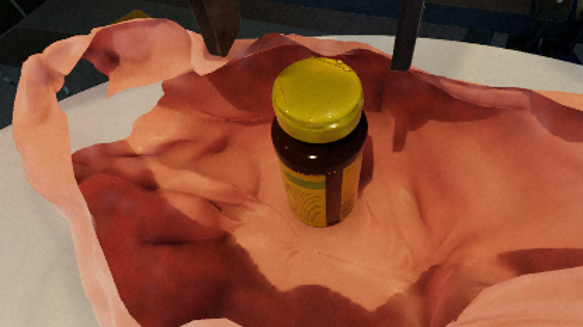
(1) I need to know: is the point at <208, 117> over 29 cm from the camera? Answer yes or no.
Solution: no
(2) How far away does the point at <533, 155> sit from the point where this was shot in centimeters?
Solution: 13.6 cm
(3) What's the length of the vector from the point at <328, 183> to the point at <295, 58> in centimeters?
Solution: 7.3 cm
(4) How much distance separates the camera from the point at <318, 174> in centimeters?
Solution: 16.0 cm
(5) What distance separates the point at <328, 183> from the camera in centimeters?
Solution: 16.9 cm
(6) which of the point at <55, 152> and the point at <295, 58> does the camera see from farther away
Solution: the point at <295, 58>
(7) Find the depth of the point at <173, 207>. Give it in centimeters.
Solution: 18.9 cm
